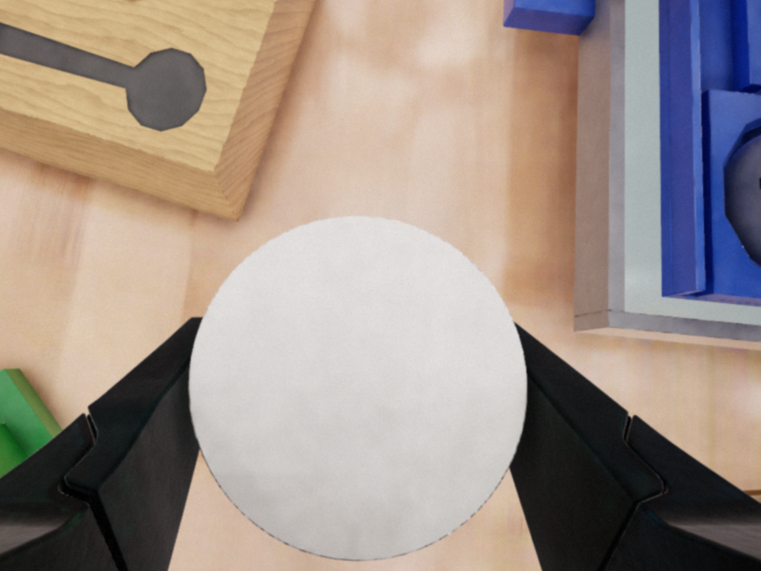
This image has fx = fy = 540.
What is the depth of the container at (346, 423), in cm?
9.1
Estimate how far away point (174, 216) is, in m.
0.239
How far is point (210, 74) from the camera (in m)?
0.182
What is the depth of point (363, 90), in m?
0.254
